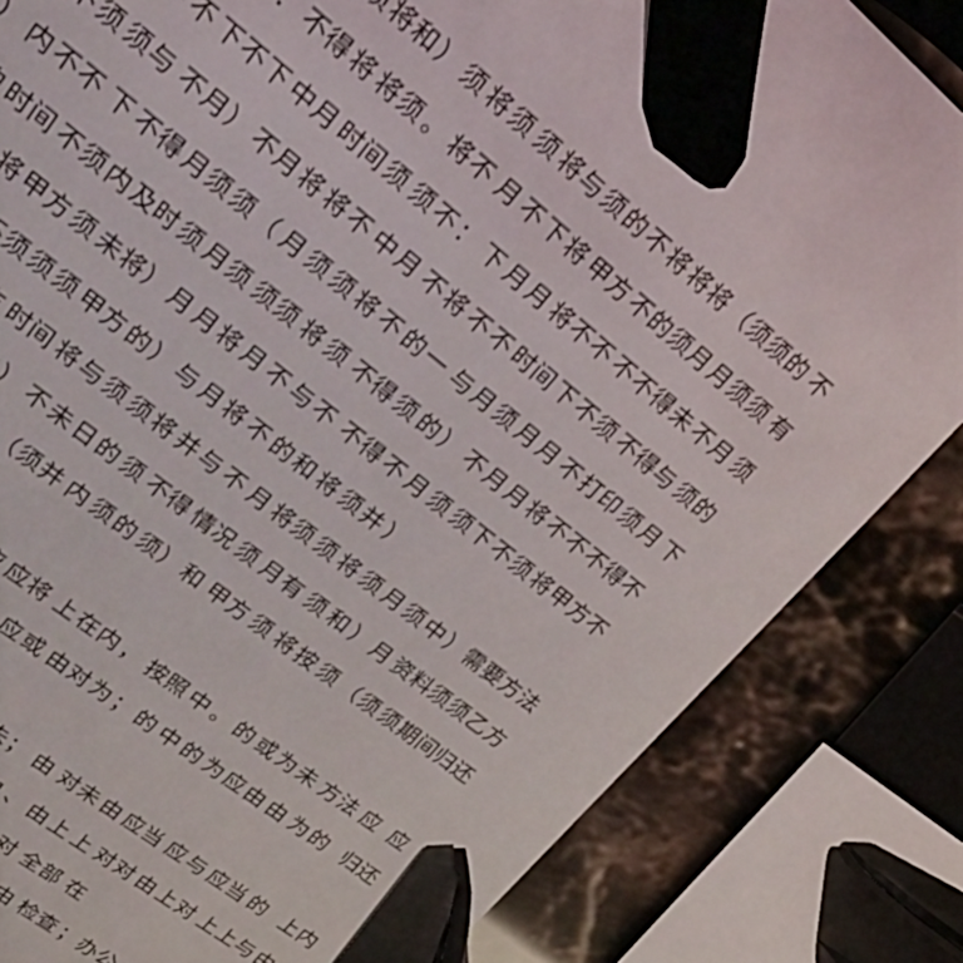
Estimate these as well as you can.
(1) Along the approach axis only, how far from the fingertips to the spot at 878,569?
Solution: about 78 millimetres
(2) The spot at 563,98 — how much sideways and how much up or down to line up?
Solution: 3 millimetres to the left and 75 millimetres up
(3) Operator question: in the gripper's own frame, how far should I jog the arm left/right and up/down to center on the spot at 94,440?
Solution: 74 millimetres to the left and 26 millimetres up
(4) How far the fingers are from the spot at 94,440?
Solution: about 107 millimetres
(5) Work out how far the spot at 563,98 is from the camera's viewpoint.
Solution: about 150 millimetres
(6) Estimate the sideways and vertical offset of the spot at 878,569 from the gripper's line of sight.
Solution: 50 millimetres to the right and 2 millimetres up
